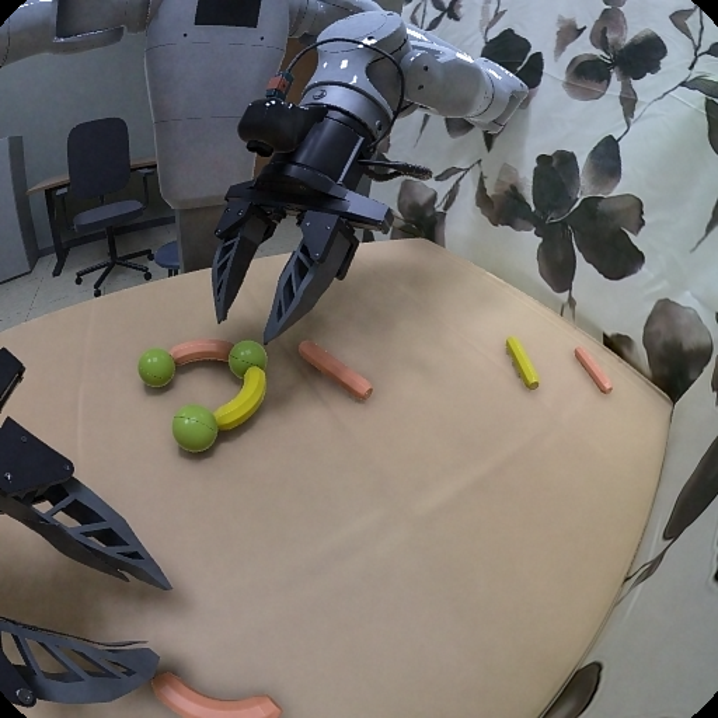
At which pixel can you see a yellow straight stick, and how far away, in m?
(526, 368), 0.340 m

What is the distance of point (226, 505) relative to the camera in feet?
0.640

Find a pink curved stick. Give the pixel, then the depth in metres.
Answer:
(197, 352), 0.280 metres

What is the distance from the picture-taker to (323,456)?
24.0cm

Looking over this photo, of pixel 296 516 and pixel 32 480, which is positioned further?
pixel 296 516

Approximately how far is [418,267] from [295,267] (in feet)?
1.276

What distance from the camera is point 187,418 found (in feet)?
0.670

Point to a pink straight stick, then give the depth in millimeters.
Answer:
(331, 369), 297 millimeters

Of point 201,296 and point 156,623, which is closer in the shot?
point 156,623

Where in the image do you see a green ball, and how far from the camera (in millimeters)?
[199, 432], 205 millimeters

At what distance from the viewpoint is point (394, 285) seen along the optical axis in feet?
1.590

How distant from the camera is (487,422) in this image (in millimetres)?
289

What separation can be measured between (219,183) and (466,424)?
1.524ft

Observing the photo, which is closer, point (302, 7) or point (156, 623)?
point (156, 623)

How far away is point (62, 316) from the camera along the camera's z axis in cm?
32.0

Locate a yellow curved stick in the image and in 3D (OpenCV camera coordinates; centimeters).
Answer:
[226, 418], at (-9.4, 4.2, 22.3)

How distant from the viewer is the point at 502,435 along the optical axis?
0.278 m

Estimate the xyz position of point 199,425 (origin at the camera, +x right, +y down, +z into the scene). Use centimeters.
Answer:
(-10.7, 4.5, 20.6)

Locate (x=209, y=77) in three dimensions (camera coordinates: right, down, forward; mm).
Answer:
(-200, -376, 309)

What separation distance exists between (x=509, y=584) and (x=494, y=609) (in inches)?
0.85

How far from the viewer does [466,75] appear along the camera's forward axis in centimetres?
24.1

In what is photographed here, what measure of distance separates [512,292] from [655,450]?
0.360m
